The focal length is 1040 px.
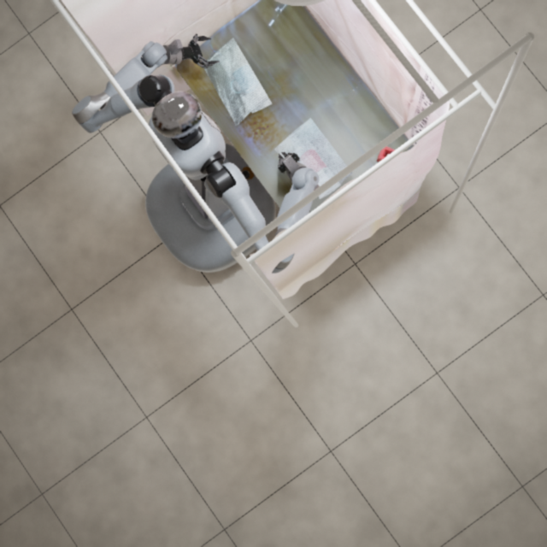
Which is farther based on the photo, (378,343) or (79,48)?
(79,48)

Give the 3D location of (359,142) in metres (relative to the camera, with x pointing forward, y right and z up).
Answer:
(4.343, 0.359, 0.548)

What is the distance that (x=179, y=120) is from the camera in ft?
11.547

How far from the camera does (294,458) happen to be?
493.3cm

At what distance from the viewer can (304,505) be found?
4.901 metres

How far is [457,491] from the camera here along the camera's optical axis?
484.9cm

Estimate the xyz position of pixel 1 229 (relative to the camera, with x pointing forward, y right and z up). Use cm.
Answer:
(520.0, -136.2, 22.0)

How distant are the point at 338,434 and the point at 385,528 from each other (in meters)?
0.484

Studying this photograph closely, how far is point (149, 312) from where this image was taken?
16.673ft

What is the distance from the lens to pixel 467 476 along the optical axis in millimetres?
4854

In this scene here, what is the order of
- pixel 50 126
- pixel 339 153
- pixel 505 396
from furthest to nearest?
pixel 50 126 → pixel 505 396 → pixel 339 153

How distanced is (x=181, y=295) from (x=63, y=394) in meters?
0.750

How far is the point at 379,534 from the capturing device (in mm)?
4855

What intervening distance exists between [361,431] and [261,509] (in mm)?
605

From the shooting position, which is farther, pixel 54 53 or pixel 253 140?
pixel 54 53

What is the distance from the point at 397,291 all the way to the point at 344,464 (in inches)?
33.79

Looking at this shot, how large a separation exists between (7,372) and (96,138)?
4.076 feet

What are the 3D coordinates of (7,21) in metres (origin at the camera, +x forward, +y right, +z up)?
(5.337, -1.367, 1.292)

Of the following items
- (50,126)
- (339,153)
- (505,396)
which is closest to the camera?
(339,153)

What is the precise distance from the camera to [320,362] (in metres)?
4.979

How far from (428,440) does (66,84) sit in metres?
2.521

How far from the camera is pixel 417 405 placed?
4.914 metres
